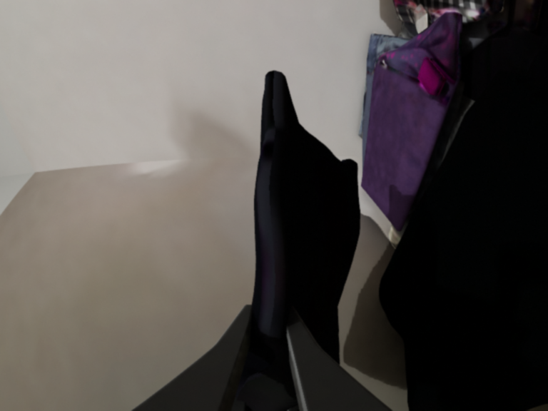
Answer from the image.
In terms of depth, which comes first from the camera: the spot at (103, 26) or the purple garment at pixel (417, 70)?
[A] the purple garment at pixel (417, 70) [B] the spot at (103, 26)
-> A
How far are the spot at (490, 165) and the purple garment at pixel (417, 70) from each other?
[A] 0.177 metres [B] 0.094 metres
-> A
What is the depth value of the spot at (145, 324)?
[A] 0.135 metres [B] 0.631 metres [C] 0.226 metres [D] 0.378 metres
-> D
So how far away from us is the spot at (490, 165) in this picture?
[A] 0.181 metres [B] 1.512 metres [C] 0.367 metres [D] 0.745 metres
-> A
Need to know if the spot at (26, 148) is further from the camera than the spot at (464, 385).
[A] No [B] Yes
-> B
